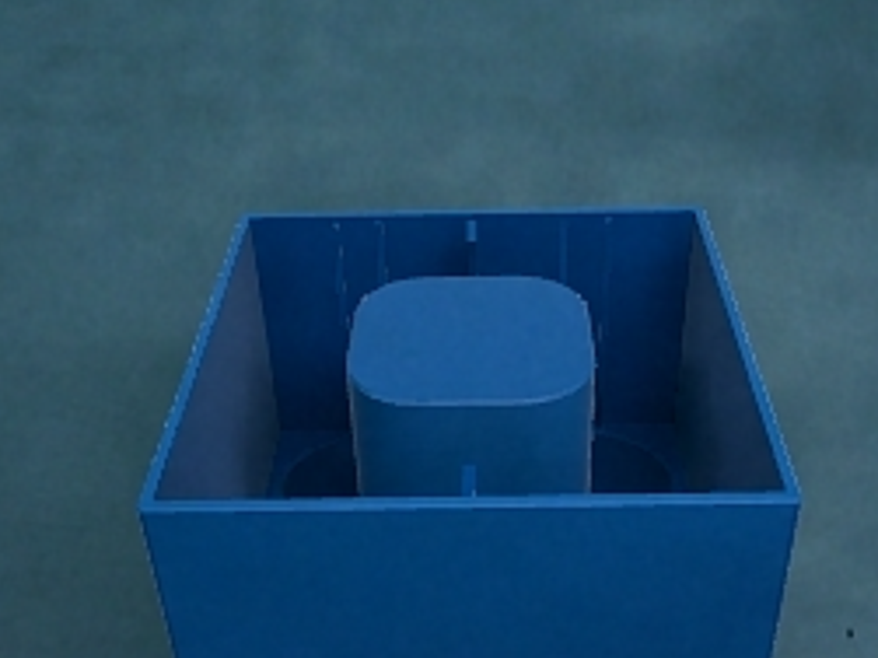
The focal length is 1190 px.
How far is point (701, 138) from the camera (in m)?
0.22
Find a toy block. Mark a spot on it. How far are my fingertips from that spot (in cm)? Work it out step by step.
Where the fingertips would meet: pixel (433, 524), depth ~ 9.8 cm
Toy block: pixel (505, 607), depth ~ 11.9 cm
Ahead = object depth - fingertip depth = 11.9 - 9.8 = 2.1 cm
Right of the fingertips ~ 0.6 cm
Down from the fingertips ~ 1.0 cm
Straight-line distance = sqrt(ahead**2 + right**2 + down**2) = sqrt(2.1**2 + 0.6**2 + 1.0**2) = 2.4 cm
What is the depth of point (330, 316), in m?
0.17
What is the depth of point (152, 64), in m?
0.22
